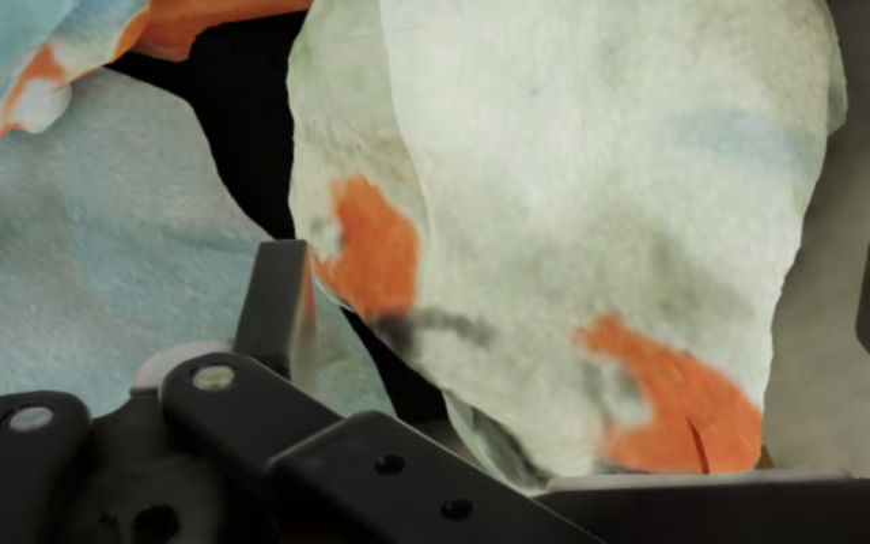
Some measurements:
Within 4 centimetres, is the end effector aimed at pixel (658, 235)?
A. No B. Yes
B.
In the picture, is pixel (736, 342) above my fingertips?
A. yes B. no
B.
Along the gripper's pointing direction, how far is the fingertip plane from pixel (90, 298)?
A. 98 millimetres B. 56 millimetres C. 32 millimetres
B.
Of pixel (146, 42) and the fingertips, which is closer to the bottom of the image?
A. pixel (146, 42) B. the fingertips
B.
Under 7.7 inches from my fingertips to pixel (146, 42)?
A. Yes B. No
A.
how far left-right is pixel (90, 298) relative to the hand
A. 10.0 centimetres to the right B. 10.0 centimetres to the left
B.
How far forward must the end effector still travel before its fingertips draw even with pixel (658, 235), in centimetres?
0.9 centimetres
